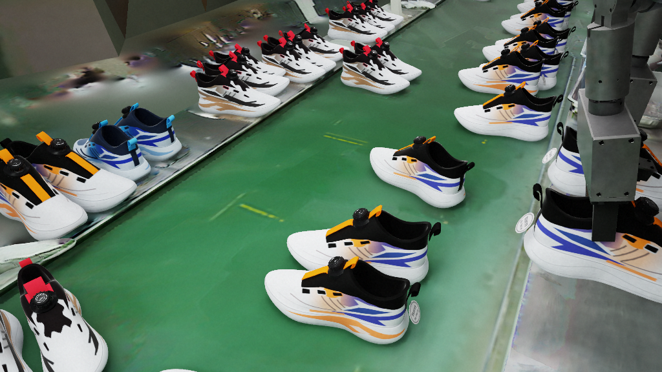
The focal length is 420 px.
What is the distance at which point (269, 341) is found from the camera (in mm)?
683

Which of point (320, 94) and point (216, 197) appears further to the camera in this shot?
point (320, 94)

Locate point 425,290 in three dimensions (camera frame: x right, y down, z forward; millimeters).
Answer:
(170, 188, 762)

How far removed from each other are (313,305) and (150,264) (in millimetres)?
361

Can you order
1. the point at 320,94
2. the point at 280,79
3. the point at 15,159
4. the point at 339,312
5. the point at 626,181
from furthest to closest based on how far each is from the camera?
the point at 320,94 > the point at 280,79 > the point at 15,159 > the point at 339,312 > the point at 626,181

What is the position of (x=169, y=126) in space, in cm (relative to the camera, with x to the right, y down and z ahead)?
(-39.7, -14.5, 103.4)

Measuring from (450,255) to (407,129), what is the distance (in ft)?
1.746

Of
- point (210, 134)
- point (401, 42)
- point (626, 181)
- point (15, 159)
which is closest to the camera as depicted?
point (626, 181)

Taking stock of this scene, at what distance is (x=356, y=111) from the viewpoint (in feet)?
4.522

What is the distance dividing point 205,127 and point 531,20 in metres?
1.613

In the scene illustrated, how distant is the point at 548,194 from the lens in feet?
1.924

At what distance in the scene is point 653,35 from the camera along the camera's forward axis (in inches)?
26.79

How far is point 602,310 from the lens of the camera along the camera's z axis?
0.664 m

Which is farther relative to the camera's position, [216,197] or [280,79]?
[280,79]

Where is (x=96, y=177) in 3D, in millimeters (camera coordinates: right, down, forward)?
(-493, -18, 888)

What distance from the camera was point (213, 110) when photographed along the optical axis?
127.6cm

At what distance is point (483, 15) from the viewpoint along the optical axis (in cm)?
233.5

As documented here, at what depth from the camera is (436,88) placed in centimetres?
151.5

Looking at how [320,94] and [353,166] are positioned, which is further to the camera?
[320,94]

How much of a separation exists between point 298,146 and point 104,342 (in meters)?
0.697

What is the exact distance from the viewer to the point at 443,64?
172.0 centimetres

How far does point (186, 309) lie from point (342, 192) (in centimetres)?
43.9

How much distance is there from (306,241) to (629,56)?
0.558 meters
